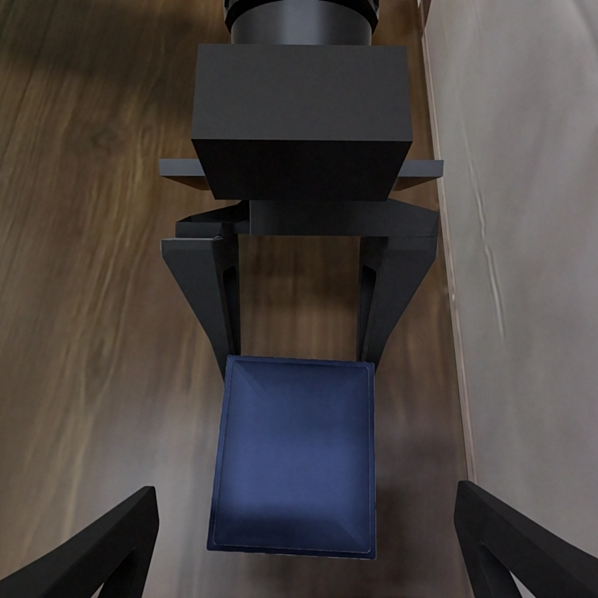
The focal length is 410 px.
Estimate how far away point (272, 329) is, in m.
0.274
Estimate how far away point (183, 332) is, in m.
0.272
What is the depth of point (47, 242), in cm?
29.5
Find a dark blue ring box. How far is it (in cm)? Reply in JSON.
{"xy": [271, 412], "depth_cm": 14.6}
